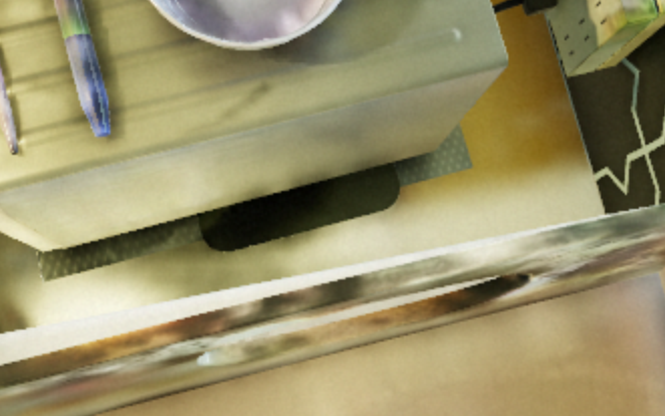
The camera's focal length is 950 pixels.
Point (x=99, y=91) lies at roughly fifty centimetres from the camera.
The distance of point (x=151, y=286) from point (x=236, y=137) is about twenty-six centimetres.
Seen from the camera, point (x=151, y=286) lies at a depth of seventy-five centimetres.
